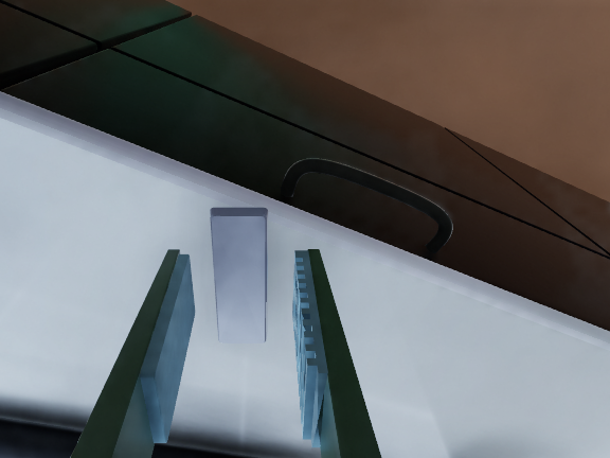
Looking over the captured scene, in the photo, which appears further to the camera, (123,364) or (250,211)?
(250,211)

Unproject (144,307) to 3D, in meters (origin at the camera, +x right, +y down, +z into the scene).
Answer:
(-0.039, 0.019, 0.100)

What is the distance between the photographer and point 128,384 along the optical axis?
0.08 m

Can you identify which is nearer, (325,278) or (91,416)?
(91,416)

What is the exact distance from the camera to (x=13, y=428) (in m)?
0.16

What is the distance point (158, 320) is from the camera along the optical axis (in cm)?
9.8

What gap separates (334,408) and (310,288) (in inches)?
1.41

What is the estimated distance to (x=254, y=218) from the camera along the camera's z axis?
120 mm

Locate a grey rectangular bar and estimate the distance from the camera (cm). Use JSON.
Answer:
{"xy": [237, 263], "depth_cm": 12.7}

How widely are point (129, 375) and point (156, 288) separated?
2.8 cm

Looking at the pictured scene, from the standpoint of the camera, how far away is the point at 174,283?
110 millimetres

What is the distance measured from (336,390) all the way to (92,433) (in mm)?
44

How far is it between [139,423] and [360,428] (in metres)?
0.04

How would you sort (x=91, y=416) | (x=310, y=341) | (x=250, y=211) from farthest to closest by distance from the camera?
(x=250, y=211) → (x=310, y=341) → (x=91, y=416)

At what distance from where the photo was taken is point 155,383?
0.09 m

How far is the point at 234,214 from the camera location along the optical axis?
0.12m

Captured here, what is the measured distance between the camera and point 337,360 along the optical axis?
9.0cm

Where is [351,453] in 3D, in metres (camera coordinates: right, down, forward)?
(0.007, 0.037, 0.072)
